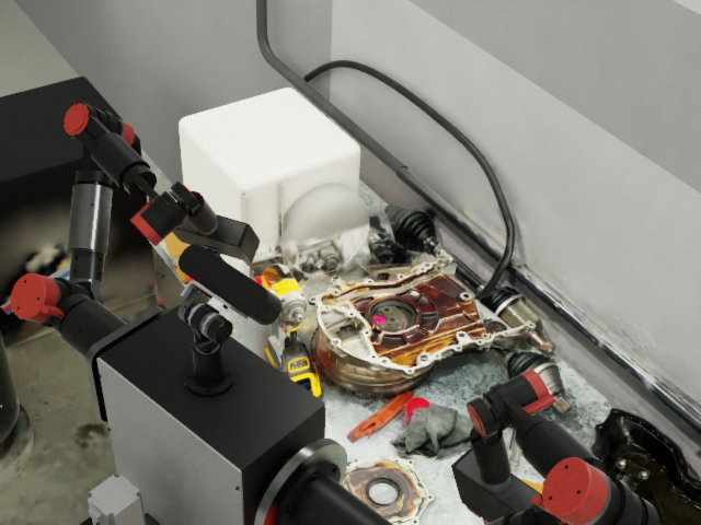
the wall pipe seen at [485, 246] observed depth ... 221cm
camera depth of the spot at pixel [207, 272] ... 129cm
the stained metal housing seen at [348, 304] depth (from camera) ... 206cm
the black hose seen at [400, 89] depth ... 236cm
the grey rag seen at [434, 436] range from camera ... 193cm
